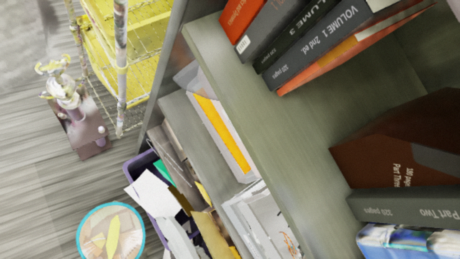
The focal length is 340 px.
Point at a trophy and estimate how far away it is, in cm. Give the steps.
Location: (78, 107)
Endpoints: (55, 114), (91, 97)
Span in the image = √((91 - 55)² + (114 - 97)²) = 40 px
Actual span ≈ 16.2 cm
Distance from the camera = focal length · actual span / span in the image = 340 · 16.2 / 40 = 137.7 cm
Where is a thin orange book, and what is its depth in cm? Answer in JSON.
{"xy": [355, 42], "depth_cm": 35.7}
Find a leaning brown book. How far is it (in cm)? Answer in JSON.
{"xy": [399, 134], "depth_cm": 41.6}
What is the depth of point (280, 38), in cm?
43.7
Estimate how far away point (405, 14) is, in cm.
38.8
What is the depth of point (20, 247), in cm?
162.0
